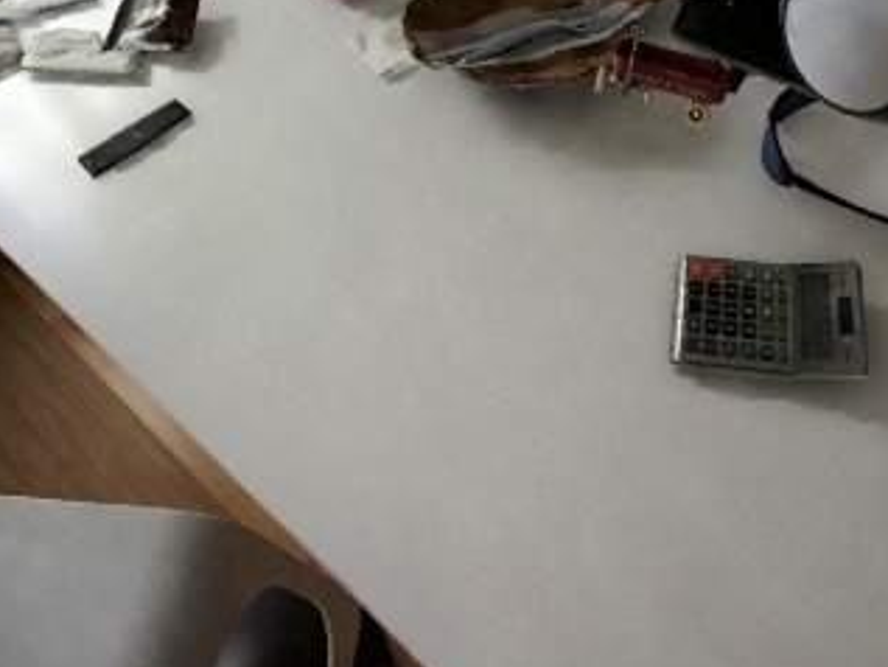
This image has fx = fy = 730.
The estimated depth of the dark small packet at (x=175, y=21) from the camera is 76.6 cm.
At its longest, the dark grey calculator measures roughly 14.5 cm.
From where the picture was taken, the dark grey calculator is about 57.7 cm away.
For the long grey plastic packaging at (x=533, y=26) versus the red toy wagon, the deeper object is the long grey plastic packaging.
